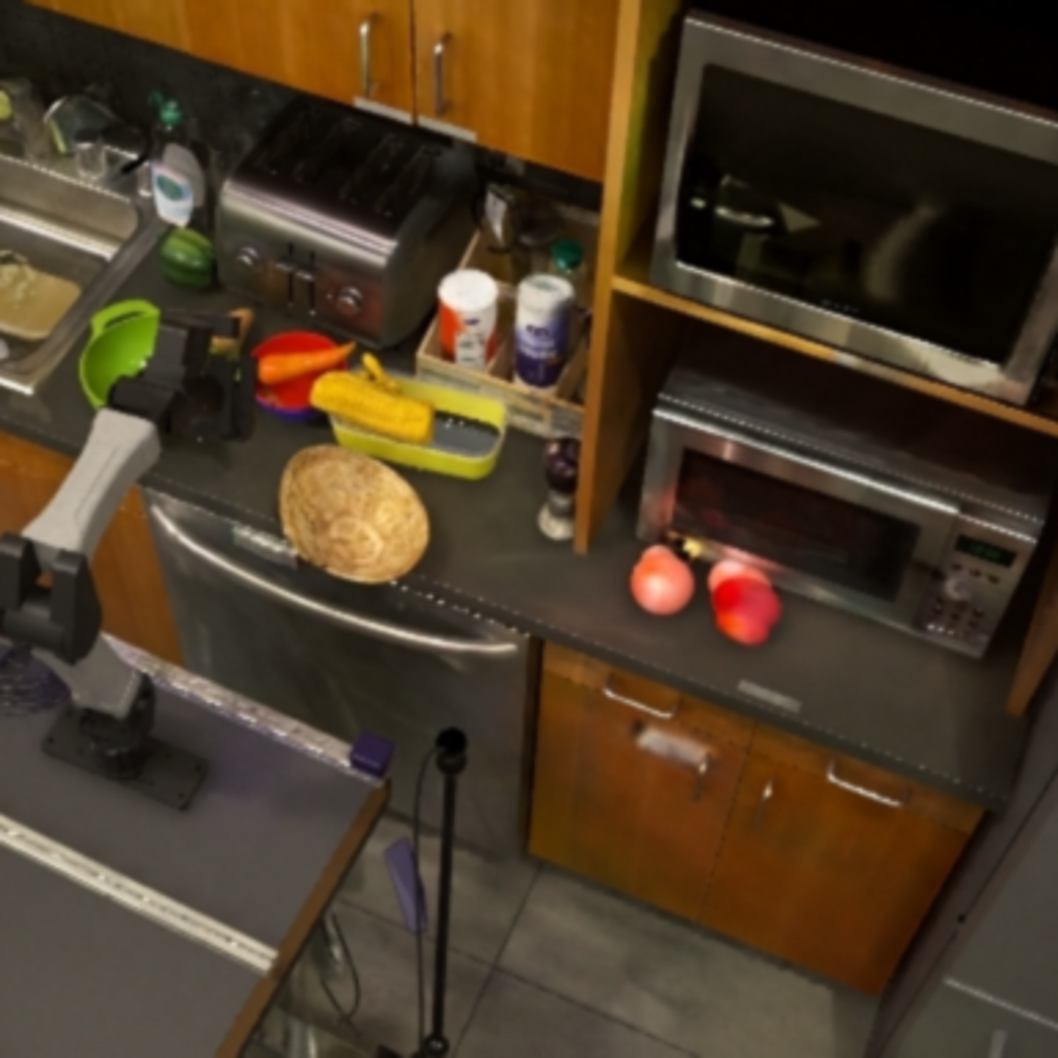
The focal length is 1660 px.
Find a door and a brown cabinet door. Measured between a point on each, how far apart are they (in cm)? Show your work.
Door: pixel (651, 841), depth ≈ 253.6 cm
Brown cabinet door: pixel (874, 883), depth ≈ 234.2 cm
Gap in the image plane ≈ 29.6 cm
Depth gap = 253.6 - 234.2 = 19.4 cm
Total distance = √(gap in the image plane² + depth gap²) = √(29.6² + 19.4²) = 35.4 cm
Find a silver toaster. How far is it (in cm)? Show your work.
Pixel: (329, 254)
Edge pixels: (303, 321), (382, 124)
Apparent span = √((382 - 303)² + (321 - 124)²) = 212 px
True span ≈ 30.1 cm
Depth = focal length × true span / apparent span = 1660 × 30.1 / 212 = 235.7 cm
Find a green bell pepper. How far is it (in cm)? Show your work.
Pixel: (191, 268)
Edge pixels: (183, 226), (190, 288)
Apparent span = √((190 - 183)² + (288 - 226)²) = 62 px
True span ≈ 9.1 cm
Depth = focal length × true span / apparent span = 1660 × 9.1 / 62 = 243.6 cm
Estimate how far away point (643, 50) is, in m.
1.562
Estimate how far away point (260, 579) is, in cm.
225.9
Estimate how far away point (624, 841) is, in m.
2.576
